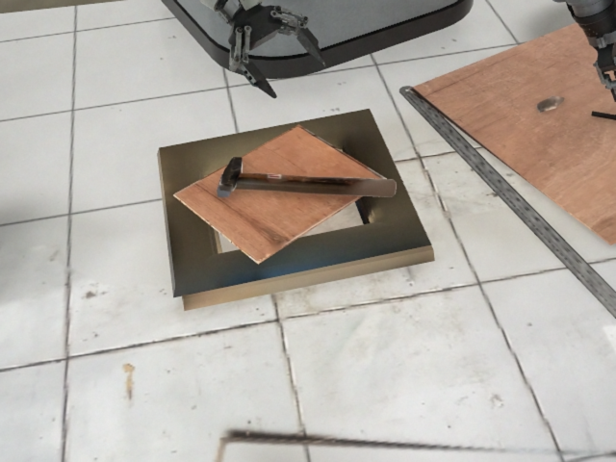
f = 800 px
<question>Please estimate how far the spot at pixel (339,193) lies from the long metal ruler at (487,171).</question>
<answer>0.30 m.</answer>
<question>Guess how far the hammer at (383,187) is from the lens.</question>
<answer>1.20 m.</answer>
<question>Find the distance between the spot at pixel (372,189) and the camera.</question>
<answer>1.20 m.</answer>
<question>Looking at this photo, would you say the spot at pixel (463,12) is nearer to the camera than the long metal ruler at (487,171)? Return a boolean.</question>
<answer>False</answer>
